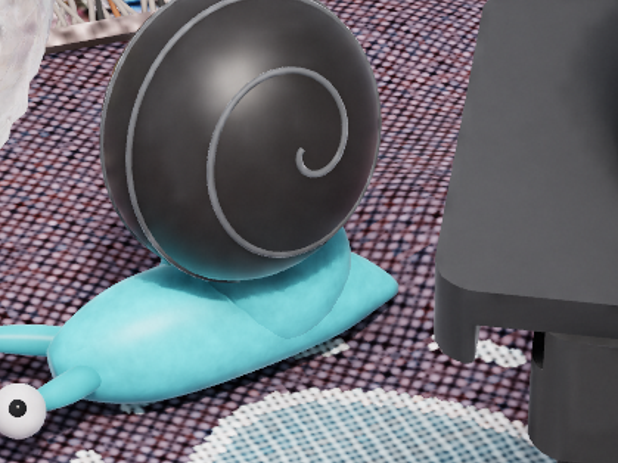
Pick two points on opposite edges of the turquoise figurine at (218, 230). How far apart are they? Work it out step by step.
Actual size ~ 9.6 cm
Edge pixels: (99, 402), (353, 37)
Apparent size = sqrt((353 - 99)**2 + (402 - 37)**2) = 445 px
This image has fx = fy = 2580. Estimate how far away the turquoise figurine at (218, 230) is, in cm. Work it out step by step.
Depth = focal length * actual size / apparent size = 2580 * 9.6 / 445 = 55.7 cm
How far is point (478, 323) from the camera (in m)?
0.325
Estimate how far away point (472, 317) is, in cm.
32.5
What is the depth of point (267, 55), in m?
0.522
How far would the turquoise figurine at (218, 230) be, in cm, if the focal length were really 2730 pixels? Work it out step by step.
Depth = focal length * actual size / apparent size = 2730 * 9.6 / 445 = 58.9 cm
